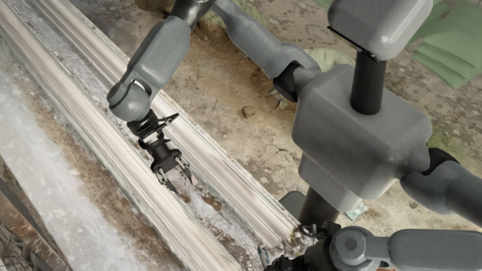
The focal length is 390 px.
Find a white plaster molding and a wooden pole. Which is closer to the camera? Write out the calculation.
White plaster molding: pixel (186, 229), depth ≈ 124.6 cm
Wooden pole: pixel (9, 221), depth ≈ 91.2 cm
Compare the depths: 91.2 < 124.6
Closer: wooden pole
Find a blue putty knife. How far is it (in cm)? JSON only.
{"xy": [264, 261], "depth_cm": 97.4}
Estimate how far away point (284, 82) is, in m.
1.048
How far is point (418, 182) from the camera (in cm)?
86.2
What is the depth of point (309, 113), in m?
0.986
